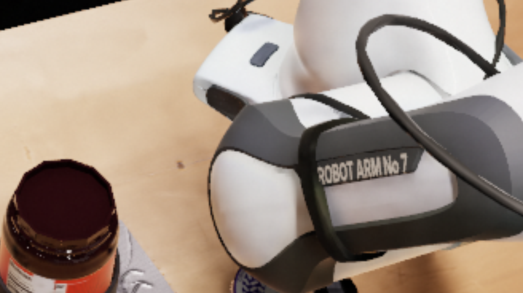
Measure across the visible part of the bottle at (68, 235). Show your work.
Actual size ≈ 7.0 cm
Endpoints: (1, 228), (117, 241)
Size in the image = √((117 - 1)² + (241 - 228)²) = 117 px
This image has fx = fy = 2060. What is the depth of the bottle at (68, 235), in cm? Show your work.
Depth = focal length · actual size / size in the image = 2060 · 7.0 / 117 = 123.2 cm
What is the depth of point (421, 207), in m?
0.912
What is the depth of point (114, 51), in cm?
147.1
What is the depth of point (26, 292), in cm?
125.0
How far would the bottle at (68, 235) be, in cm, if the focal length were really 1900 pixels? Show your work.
Depth = focal length · actual size / size in the image = 1900 · 7.0 / 117 = 113.7 cm
